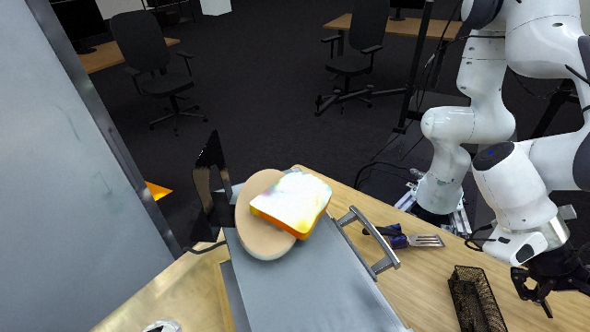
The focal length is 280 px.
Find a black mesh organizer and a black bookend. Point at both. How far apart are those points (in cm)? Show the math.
Black mesh organizer: pixel (451, 284), depth ≈ 63.8 cm
Black bookend: pixel (219, 208), depth ≈ 53.0 cm
Gap in the image plane ≈ 53.6 cm
Depth gap = 63.8 - 53.0 = 10.8 cm
Distance = √(gap in the image plane² + depth gap²) = √(53.6² + 10.8²) = 54.7 cm
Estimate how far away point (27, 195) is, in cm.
80.3
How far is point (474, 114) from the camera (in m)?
0.81
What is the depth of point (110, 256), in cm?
110.3
